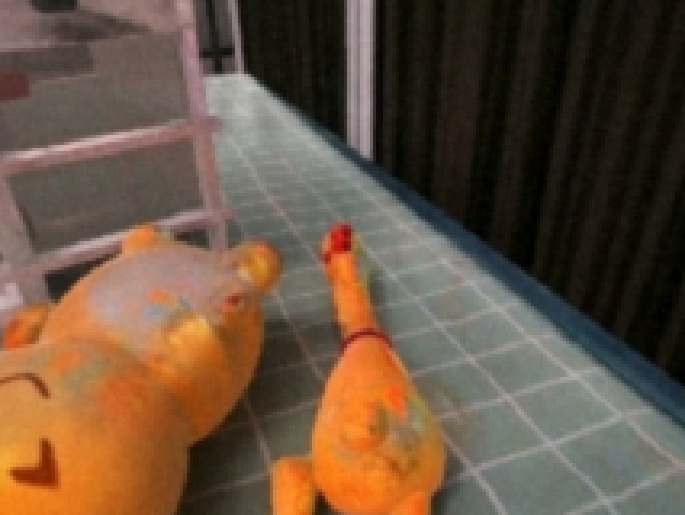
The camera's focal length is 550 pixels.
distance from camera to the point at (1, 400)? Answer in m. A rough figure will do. About 0.19 m.
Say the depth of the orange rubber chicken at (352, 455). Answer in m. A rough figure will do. About 0.23 m.
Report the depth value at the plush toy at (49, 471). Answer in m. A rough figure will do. About 0.18 m.
